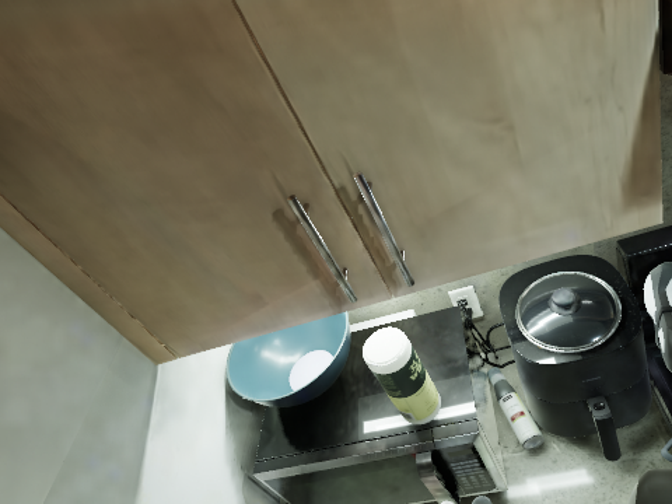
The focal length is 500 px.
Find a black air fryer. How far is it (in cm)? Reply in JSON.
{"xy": [578, 375], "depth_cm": 95.5}
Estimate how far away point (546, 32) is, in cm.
52.9
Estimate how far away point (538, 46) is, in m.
0.539
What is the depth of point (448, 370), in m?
1.027
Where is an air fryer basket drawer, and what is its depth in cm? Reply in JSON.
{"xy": [606, 419], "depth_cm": 96.1}
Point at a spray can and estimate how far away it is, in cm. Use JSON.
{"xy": [501, 389], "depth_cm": 120.2}
